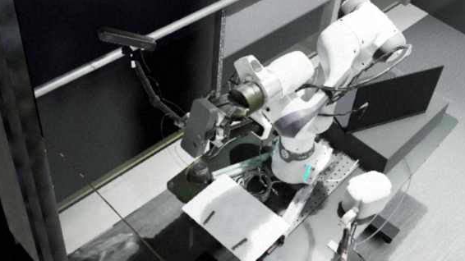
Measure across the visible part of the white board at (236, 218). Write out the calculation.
True span ~ 29.8 cm
Endpoints: (203, 189), (269, 247)
Apparent span = sqrt((269 - 203)**2 + (247 - 189)**2) = 88 px
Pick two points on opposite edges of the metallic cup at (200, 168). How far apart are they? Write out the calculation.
True span ~ 8.3 cm
Endpoints: (200, 160), (200, 184)
Apparent span = 184 - 160 = 24 px
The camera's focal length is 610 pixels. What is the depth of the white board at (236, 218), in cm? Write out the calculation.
Distance from the camera = focal length * true span / apparent span = 610 * 29.8 / 88 = 206.6 cm
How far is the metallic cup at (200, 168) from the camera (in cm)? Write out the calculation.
Distance from the camera = focal length * true span / apparent span = 610 * 8.3 / 24 = 211.0 cm
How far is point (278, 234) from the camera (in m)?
1.957
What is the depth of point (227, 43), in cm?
307.6
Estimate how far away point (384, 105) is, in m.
2.187
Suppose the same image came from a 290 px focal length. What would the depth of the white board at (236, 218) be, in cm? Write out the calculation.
Distance from the camera = focal length * true span / apparent span = 290 * 29.8 / 88 = 98.2 cm
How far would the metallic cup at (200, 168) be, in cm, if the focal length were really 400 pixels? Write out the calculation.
Distance from the camera = focal length * true span / apparent span = 400 * 8.3 / 24 = 138.3 cm
